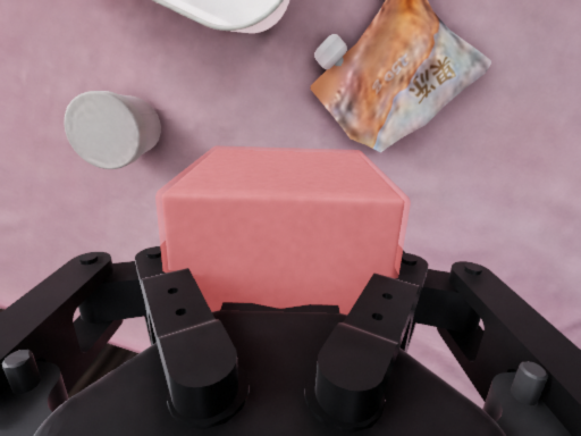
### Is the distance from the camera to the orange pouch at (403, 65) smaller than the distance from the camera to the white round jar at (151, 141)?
Yes.

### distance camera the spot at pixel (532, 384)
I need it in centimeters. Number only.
6.9

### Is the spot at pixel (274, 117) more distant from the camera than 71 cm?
No.

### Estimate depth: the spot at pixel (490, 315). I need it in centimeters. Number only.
8.8

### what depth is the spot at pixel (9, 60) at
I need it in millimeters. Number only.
281

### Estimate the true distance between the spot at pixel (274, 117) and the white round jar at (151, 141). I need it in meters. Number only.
0.103

